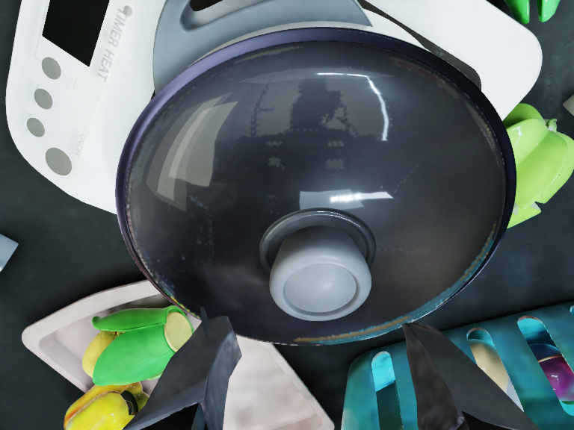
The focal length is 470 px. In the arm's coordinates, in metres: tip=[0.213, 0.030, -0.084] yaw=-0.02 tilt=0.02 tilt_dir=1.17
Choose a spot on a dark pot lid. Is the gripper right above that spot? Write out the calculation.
Dark pot lid: pixel (309, 227)
Going straight down, the gripper lands at: (319, 301)
Error right in the image ≈ -0.002 m
Error up in the image ≈ 0.014 m
Image right, in the arm's axes = (cos(yaw), sin(yaw)) = (cos(-0.02), sin(-0.02)) = (1.000, -0.020)
Image up, in the arm's axes = (-sin(yaw), cos(yaw)) = (0.020, 1.000)
Move = error right * image right + error up * image up = -0.002 * (1.000, -0.020) + 0.014 * (0.020, 1.000) = (-0.002, 0.014) m
New position = tip + move = (0.213, 0.030) + (-0.002, 0.014) = (0.211, 0.044) m
Length of the move = sqrt((-0.002)^2 + 0.014^2) = 0.014 m
Lined up (within 0.02 m)? 0.014 < 0.02, so yes
